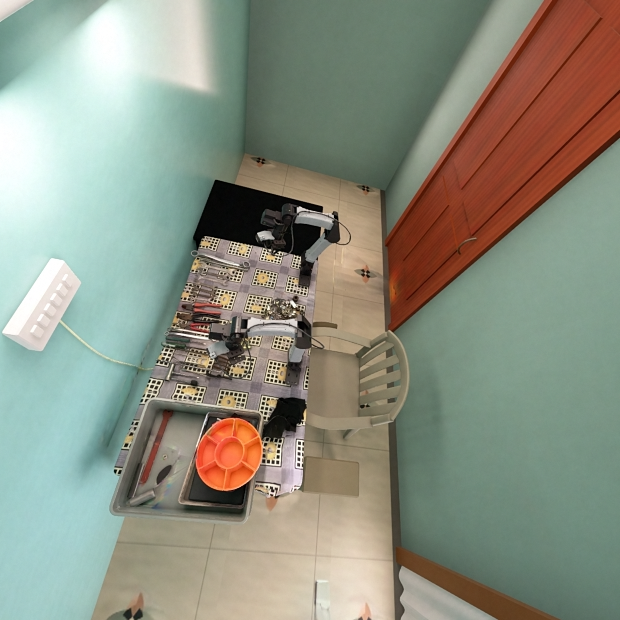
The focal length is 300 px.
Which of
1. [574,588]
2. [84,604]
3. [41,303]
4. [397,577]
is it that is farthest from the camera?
[397,577]

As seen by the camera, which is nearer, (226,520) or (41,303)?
(41,303)

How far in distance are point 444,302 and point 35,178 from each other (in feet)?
6.271

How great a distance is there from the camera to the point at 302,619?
62.04 inches

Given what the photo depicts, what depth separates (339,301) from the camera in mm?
2579

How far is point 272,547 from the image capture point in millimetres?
1688

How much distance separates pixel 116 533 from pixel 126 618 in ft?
1.230

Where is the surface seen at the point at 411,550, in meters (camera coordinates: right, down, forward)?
(0.590, 1.402, 1.729)

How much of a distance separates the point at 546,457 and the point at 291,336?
3.363 ft

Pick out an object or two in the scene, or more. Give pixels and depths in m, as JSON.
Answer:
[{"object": "tan plastic stool", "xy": [332, 479], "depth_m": 1.520}, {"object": "plastic chair", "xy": [336, 382], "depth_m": 1.775}, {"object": "orange divided tray", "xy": [230, 449], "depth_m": 1.133}, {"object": "black cloth", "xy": [290, 416], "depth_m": 1.361}]

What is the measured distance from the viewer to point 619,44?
3.588ft

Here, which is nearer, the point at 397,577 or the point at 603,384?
the point at 603,384

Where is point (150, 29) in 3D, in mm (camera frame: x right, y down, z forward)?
(-507, -891, 944)

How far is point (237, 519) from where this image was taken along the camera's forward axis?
104.4 centimetres

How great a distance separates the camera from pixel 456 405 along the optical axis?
1.592m

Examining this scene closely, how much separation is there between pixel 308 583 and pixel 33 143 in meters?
2.201

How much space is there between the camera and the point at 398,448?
207.8 centimetres

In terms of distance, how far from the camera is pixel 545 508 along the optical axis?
3.443 ft
